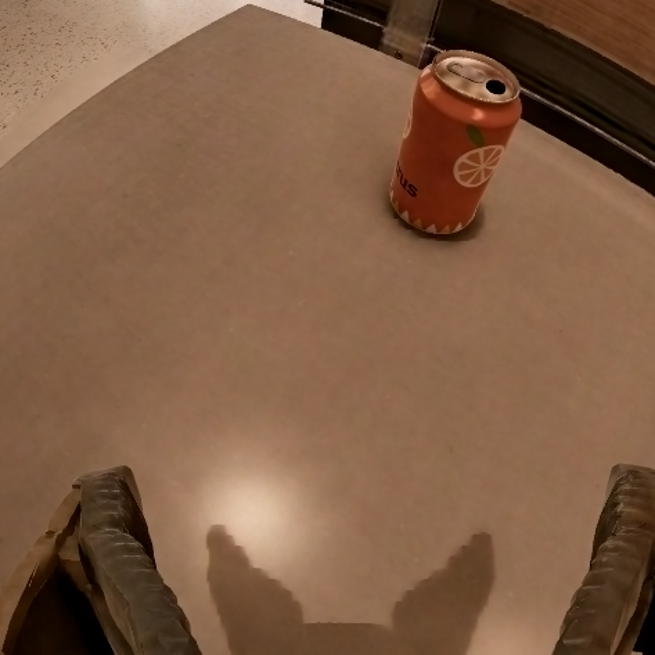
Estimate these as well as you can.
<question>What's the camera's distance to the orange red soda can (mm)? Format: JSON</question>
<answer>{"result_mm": 264}</answer>
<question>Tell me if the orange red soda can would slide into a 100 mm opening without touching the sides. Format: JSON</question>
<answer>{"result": true}</answer>
